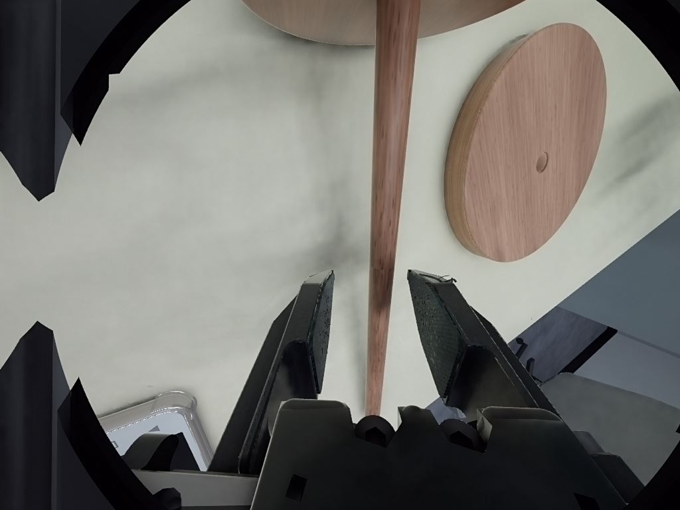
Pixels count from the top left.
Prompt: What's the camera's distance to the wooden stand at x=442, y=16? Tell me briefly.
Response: I'd estimate 73 millimeters.

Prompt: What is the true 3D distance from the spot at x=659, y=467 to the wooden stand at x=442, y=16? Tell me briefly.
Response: Roughly 382 millimeters in a straight line.

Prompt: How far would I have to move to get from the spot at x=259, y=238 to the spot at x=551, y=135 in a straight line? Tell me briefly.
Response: ~195 millimeters

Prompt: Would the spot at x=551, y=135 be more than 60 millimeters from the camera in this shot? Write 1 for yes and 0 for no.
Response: 1

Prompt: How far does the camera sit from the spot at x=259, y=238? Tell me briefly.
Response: The depth is 105 millimeters.

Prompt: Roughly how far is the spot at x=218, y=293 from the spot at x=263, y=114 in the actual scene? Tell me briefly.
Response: Approximately 84 millimeters.

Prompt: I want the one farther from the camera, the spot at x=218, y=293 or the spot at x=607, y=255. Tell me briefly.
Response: I'd go with the spot at x=607, y=255.

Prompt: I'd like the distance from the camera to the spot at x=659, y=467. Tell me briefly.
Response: Roughly 189 millimeters from the viewpoint.

